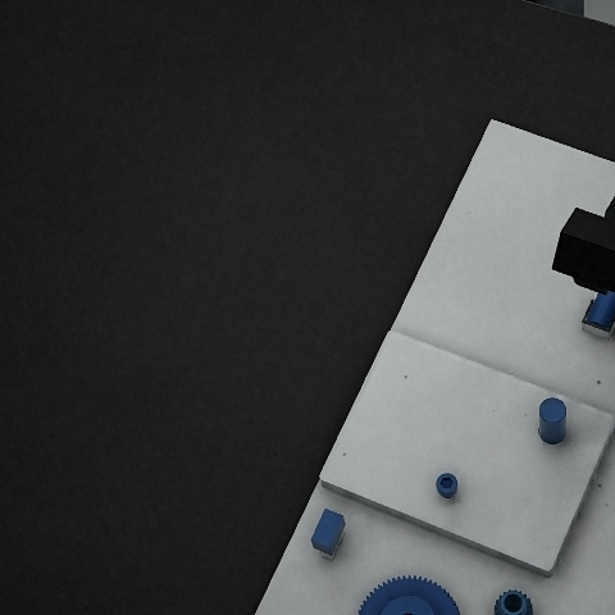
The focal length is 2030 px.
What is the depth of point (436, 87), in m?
1.345
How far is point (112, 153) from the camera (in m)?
1.341
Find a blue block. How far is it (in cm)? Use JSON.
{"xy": [335, 529], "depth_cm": 119.2}
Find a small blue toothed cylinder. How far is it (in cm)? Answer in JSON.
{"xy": [500, 604], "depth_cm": 117.4}
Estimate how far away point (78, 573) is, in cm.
122.7
